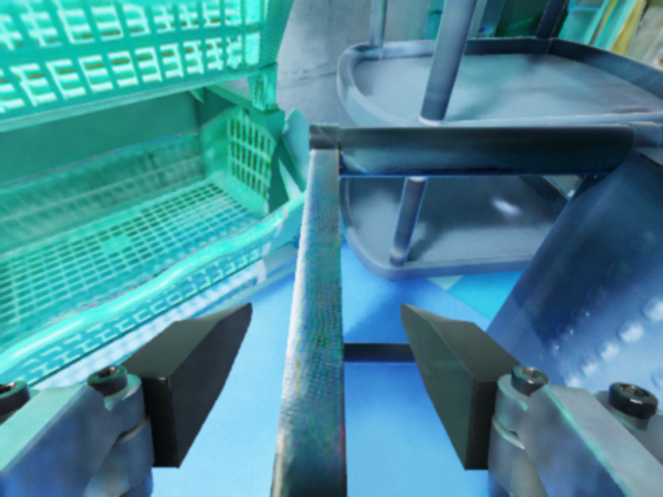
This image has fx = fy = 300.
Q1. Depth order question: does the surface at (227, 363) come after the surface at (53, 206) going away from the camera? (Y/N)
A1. N

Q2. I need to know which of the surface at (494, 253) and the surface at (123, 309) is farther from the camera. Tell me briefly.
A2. The surface at (494, 253) is the more distant one.

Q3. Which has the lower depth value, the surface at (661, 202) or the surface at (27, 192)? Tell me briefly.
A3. It looks like the surface at (661, 202) is nearer.

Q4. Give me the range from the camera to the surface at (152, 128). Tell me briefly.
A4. Roughly 51.5 cm from the viewpoint.

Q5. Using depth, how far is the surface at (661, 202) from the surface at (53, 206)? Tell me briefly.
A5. Close to 70.0 cm.

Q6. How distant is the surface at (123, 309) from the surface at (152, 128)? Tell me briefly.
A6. Best guess: 37.4 cm.

